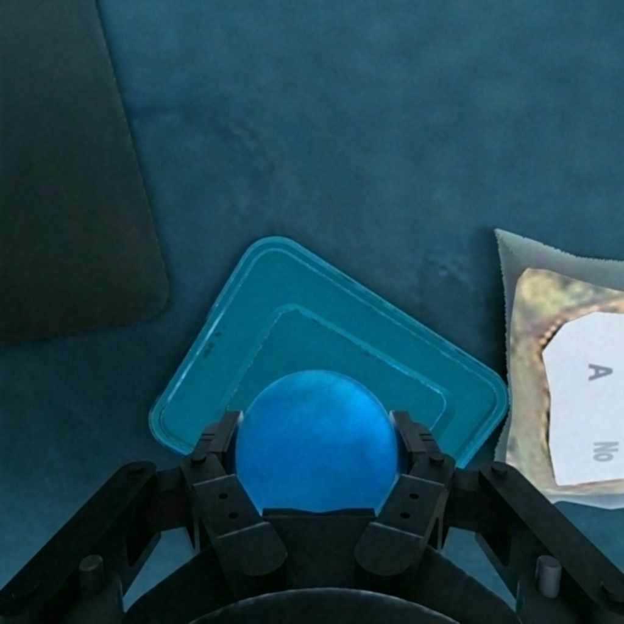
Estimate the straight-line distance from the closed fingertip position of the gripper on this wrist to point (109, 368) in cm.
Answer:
11.1

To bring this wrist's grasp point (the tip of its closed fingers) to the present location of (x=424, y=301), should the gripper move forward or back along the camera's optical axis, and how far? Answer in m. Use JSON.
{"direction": "forward", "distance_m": 0.026}

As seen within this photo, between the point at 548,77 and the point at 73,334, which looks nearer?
the point at 548,77

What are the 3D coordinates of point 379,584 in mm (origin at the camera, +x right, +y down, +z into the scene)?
(14, 55, 93)

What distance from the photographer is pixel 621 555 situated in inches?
9.91

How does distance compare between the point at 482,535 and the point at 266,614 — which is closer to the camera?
the point at 266,614

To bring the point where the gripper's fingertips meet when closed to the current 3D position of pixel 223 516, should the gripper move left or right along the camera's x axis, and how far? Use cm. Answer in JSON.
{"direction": "left", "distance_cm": 2.4}

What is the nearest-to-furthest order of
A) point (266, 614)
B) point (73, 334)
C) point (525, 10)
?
point (266, 614) → point (525, 10) → point (73, 334)

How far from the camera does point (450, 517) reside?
0.15m

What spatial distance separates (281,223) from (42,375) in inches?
5.58

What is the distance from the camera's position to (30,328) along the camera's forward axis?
221 mm

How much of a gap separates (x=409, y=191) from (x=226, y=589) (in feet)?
0.56

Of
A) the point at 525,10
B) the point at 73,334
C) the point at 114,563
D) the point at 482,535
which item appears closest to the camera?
the point at 114,563

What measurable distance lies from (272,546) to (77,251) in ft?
0.56

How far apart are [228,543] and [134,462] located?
0.06 metres

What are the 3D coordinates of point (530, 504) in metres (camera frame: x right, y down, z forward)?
(0.060, 0.053, 0.127)

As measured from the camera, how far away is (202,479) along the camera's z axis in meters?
0.14

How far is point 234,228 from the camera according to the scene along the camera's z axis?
0.698 ft

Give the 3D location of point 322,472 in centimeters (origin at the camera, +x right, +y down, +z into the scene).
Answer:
(0.3, 5.2, 15.0)

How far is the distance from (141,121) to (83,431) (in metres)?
0.15

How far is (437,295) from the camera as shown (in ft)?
0.72

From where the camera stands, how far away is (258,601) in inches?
2.60

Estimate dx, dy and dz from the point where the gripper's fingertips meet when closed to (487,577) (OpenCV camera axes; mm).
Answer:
(95, 96, 61)

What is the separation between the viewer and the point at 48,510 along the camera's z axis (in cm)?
24.7

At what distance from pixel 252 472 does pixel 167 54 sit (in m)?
0.17

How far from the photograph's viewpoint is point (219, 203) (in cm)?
21.0

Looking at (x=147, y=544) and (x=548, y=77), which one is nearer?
(x=147, y=544)
